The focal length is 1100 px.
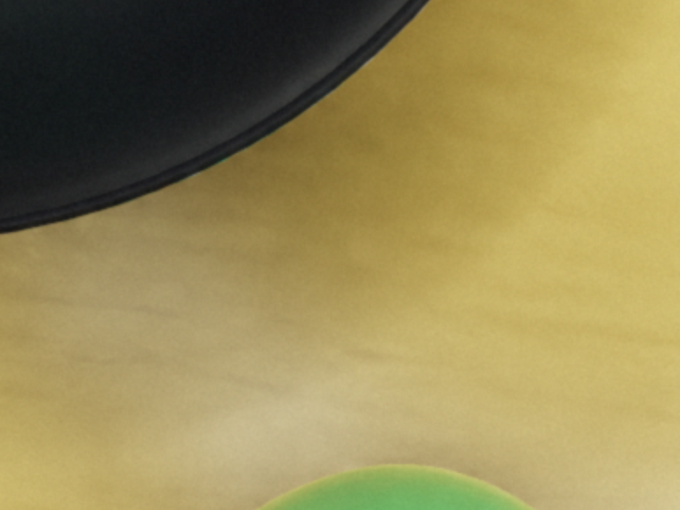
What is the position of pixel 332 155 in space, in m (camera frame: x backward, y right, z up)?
(-0.190, -0.001, 0.016)

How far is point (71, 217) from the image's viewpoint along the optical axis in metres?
0.126

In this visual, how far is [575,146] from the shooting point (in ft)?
0.614

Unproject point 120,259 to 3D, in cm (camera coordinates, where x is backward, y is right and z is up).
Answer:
(-19.7, -3.8, -0.1)

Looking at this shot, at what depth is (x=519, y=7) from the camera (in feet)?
0.602

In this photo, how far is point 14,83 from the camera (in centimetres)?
16.7

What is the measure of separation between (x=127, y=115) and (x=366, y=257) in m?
0.055

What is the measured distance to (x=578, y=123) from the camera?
7.34 inches

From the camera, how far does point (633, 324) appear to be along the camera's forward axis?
0.192 meters

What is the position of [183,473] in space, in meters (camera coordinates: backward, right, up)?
(-0.204, -0.029, -0.041)

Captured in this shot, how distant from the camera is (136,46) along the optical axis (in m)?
0.167

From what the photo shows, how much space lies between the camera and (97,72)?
0.542 feet

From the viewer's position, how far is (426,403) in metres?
0.198
